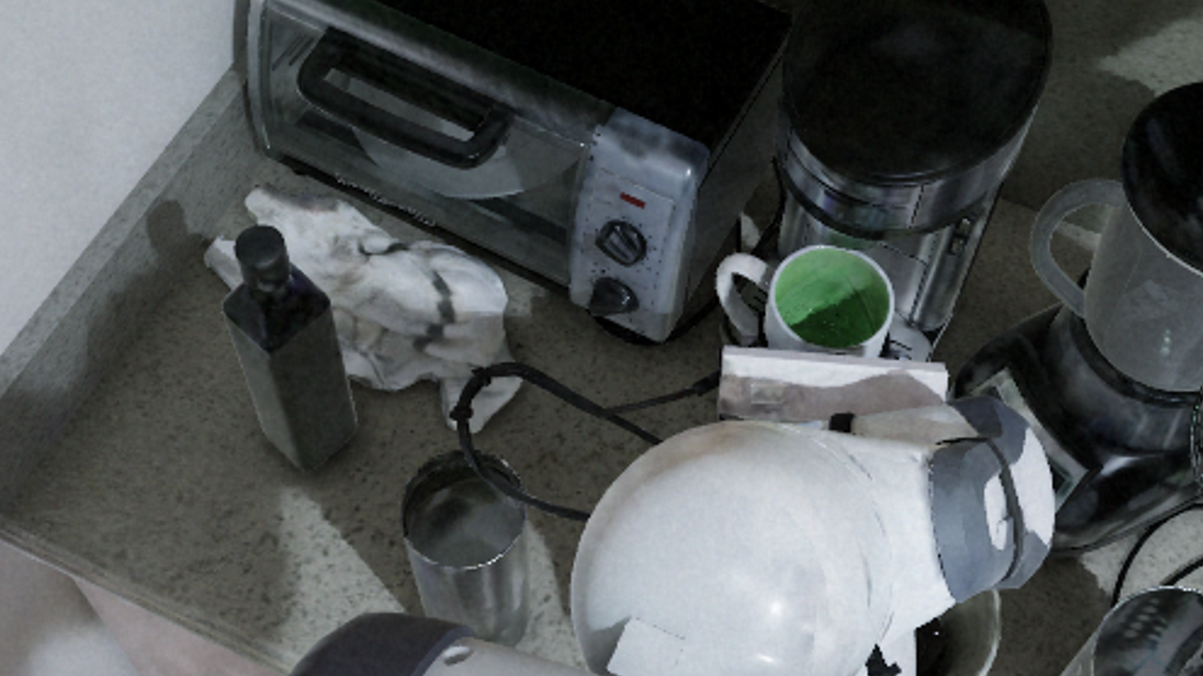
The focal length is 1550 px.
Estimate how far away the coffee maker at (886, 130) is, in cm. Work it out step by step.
Real span ≈ 16.5 cm
Opposite edges: (780, 87), (1005, 178)
Span in the image = √((1005 - 780)² + (178 - 87)²) = 243 px
Depth = focal length × real span / span in the image = 1550 × 16.5 / 243 = 105.2 cm
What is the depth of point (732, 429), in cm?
54.6
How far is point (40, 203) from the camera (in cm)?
108.4
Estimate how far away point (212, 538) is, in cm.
113.6
